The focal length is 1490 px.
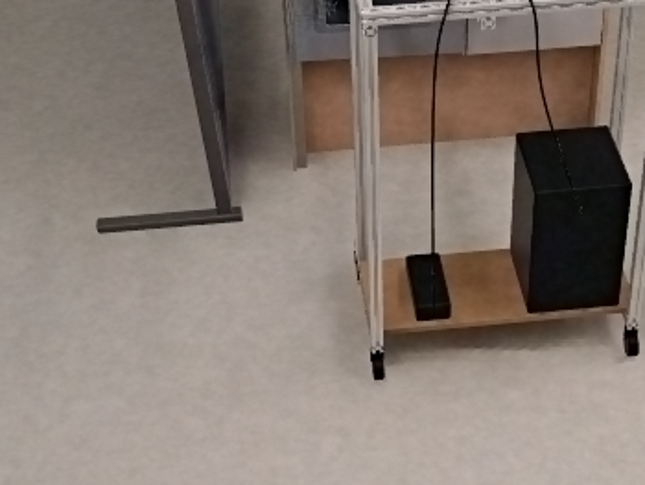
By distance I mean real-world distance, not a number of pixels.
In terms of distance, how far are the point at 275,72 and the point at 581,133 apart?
100.2 cm

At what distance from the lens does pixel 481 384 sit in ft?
8.29

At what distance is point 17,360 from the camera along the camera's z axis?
8.598 ft

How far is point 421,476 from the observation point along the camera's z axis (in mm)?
2372

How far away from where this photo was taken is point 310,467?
7.867ft

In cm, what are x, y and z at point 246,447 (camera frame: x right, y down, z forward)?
(-12.4, 33.3, 243.8)

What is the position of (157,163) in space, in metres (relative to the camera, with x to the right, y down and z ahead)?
(-0.336, -0.162, 3.057)

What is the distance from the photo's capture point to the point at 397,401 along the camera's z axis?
250.4 cm

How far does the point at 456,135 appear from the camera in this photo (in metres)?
3.07

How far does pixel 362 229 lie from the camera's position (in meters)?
2.62

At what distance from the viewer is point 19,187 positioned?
9.882ft

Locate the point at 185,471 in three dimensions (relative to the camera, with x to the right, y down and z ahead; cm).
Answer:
(-22.0, 36.7, 240.4)

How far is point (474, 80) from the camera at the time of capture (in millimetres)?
2986
